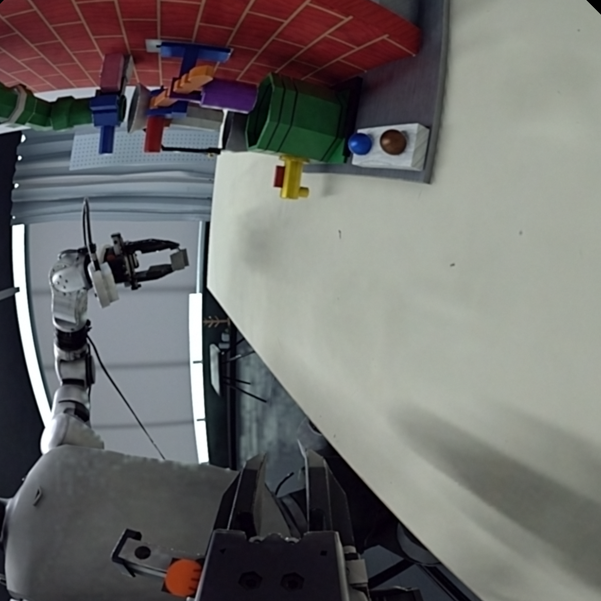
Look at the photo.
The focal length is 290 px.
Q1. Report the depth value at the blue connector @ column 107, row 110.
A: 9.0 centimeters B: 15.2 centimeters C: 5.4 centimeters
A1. B

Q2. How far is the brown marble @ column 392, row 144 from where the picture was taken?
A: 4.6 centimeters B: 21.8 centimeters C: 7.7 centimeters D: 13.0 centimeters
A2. D

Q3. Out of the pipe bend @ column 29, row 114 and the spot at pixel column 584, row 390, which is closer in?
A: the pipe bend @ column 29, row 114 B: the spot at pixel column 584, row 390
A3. B

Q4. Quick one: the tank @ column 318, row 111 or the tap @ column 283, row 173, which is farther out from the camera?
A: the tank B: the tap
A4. B

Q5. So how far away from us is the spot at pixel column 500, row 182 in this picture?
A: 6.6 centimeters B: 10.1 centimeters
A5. B

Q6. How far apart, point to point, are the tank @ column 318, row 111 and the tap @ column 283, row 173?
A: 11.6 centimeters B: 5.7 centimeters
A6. B

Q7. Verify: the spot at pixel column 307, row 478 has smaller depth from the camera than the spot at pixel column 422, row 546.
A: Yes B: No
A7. A

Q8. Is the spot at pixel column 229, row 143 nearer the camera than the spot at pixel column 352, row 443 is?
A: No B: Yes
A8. A

